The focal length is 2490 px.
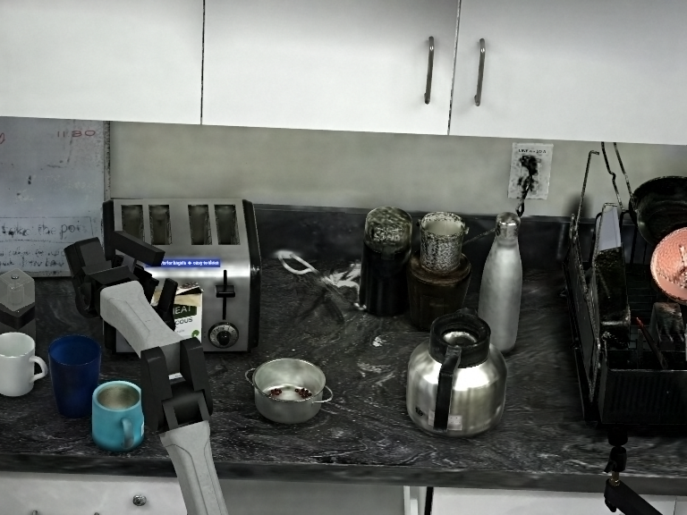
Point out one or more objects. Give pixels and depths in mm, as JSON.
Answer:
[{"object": "black dish rack", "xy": [577, 321], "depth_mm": 4339}, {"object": "bottle", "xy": [502, 297], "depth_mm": 4205}, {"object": "silver coffee carafe", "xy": [476, 393], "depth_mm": 4028}, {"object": "blue cup", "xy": [80, 381], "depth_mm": 4011}]

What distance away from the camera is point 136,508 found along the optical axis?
4.065m

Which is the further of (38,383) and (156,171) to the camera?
(156,171)

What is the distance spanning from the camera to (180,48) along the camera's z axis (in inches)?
153.78

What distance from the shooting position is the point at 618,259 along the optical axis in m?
4.099

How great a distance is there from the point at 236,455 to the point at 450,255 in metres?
0.534

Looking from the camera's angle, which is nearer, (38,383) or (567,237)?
(38,383)

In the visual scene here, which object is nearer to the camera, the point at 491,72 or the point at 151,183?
the point at 491,72

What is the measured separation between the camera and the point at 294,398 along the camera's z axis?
4139 millimetres

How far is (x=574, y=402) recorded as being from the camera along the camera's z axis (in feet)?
13.698

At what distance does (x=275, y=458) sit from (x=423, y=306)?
0.443 metres

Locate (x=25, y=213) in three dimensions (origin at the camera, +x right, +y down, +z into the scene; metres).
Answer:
(-0.557, -0.078, 4.357)

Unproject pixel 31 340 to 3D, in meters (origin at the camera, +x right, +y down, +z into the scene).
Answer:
(-0.514, 0.137, 4.101)

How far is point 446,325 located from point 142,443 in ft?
1.745

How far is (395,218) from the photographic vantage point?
429.3 cm

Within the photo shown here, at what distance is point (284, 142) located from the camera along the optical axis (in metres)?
4.378

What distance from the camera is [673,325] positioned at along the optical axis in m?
4.114

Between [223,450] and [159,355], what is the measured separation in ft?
1.367
